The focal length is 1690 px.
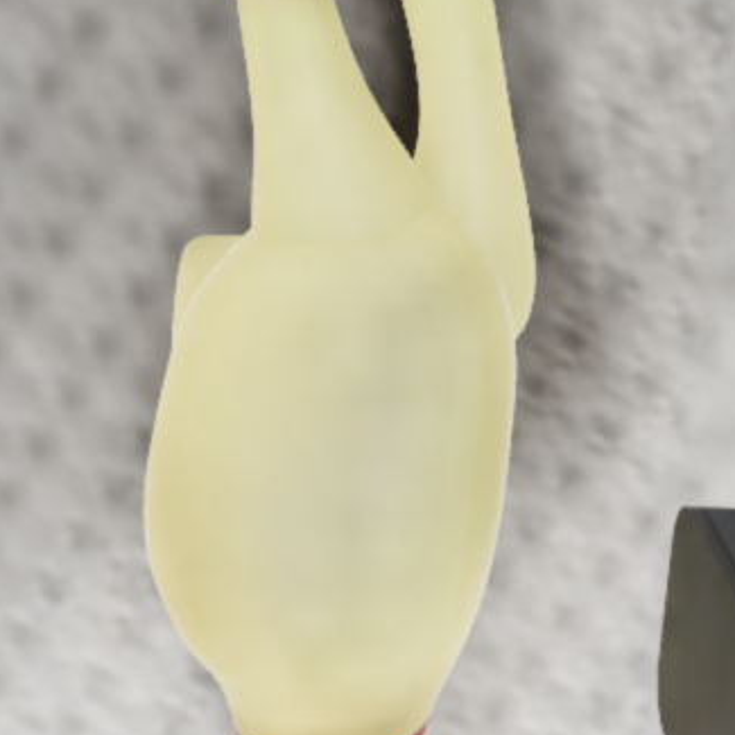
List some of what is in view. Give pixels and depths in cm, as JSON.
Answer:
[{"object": "yellow rubber chicken", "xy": [317, 543], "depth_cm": 17.2}]

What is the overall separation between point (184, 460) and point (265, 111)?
3.7 centimetres

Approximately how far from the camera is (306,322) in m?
0.171

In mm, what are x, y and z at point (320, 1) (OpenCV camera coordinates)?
(-5, -37, 169)

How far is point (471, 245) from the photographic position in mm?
181

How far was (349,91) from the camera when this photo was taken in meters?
0.171

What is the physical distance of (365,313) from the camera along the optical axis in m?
0.171

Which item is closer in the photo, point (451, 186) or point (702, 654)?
point (702, 654)

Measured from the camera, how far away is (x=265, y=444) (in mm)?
171

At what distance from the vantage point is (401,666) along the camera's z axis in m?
0.184

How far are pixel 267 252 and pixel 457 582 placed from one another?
4.0 cm

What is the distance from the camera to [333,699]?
186mm

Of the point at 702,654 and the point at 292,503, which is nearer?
the point at 702,654

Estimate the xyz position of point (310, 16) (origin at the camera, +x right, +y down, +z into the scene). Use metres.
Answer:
(-0.006, -0.035, 0.168)

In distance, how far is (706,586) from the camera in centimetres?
14.1
